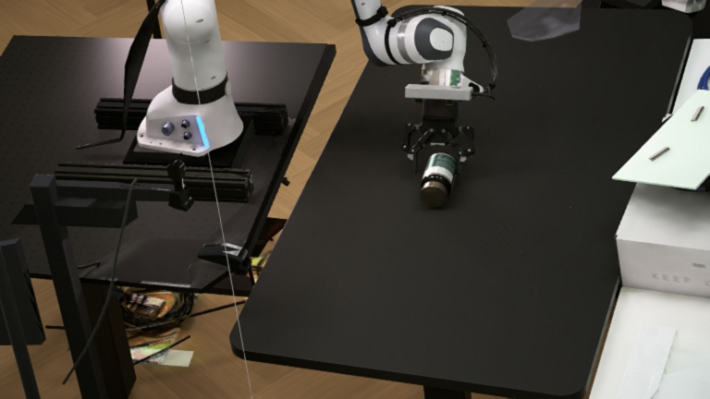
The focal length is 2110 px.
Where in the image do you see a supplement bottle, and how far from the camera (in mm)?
(446,164), 4327 mm

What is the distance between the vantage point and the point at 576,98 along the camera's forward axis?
457.2 cm

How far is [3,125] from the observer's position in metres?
4.69

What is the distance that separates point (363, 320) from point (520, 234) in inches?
15.28

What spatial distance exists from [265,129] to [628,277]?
0.91 meters

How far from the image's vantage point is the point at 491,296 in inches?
160.22

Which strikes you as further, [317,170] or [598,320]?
[317,170]

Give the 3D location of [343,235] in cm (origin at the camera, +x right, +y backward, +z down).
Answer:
(-2.3, -427.1, 7.4)

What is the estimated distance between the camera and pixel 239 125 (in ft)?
14.58

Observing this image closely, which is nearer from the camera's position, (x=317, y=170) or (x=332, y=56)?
(x=317, y=170)

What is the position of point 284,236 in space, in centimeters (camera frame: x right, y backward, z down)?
(-14.4, -428.9, 7.6)

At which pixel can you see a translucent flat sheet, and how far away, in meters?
[541, 27], 4.782 meters

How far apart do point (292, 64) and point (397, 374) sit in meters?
1.07

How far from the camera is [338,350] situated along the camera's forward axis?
3.99m

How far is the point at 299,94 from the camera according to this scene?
4.66 m

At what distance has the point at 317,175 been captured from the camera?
4448mm

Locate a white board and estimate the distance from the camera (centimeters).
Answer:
[679,150], 409.3 centimeters

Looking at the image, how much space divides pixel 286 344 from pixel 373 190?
496 mm

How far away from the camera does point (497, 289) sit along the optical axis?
4.08m

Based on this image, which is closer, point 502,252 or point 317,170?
point 502,252
